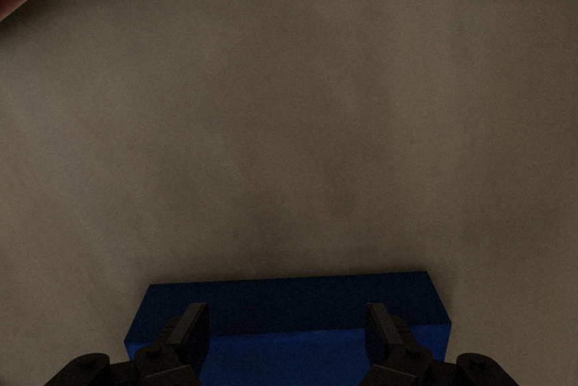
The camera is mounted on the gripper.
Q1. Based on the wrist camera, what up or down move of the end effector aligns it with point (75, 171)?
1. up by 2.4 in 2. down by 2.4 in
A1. 1

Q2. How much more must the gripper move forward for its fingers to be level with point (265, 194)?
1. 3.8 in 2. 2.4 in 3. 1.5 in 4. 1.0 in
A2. 3

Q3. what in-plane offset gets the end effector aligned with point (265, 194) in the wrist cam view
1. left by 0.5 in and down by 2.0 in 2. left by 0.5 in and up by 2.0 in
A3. 2

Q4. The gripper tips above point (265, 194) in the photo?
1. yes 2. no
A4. 2

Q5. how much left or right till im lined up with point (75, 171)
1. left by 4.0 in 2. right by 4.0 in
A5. 1

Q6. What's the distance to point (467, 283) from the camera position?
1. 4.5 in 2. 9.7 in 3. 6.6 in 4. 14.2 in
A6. 2

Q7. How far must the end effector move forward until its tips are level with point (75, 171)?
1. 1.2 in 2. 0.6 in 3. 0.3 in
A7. 1

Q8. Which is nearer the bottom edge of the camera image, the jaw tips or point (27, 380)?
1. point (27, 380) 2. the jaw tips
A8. 1

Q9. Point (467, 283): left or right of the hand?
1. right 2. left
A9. 1

